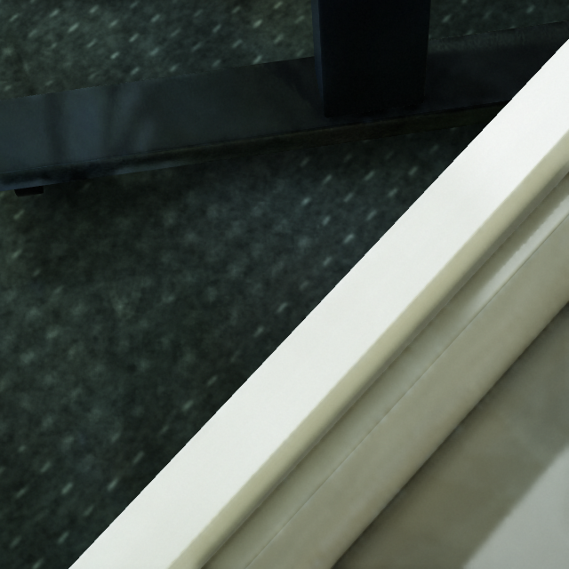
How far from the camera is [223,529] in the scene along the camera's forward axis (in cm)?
34.4

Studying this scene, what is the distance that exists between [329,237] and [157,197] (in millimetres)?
147

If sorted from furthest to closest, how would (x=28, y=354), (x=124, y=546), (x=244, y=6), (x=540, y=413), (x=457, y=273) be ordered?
(x=244, y=6) > (x=28, y=354) > (x=540, y=413) > (x=457, y=273) > (x=124, y=546)

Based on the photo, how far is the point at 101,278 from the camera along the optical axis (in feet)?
3.582

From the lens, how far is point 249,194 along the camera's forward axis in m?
1.117

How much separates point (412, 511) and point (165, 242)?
682 millimetres

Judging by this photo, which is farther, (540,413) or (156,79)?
(156,79)

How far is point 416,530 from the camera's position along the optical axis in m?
0.441

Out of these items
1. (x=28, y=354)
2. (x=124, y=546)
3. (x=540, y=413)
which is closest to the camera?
(x=124, y=546)

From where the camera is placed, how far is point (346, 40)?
97.7cm

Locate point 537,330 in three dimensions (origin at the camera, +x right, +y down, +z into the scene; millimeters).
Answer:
(86, 16, 461)

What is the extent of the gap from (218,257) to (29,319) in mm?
158

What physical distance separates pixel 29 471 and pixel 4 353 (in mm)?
101

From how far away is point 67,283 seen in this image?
109.2cm

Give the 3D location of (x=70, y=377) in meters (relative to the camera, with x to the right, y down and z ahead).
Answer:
(-0.166, 0.072, 1.057)

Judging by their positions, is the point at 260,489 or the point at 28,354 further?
the point at 28,354

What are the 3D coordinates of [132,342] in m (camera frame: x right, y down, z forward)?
(-0.119, 0.046, 1.066)

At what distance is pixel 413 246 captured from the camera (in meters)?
0.358

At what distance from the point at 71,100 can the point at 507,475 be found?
0.718 metres

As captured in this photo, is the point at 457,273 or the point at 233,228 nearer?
the point at 457,273

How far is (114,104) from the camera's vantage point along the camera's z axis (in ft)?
3.560

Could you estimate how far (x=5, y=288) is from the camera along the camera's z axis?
1093 mm

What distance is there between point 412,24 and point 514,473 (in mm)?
580
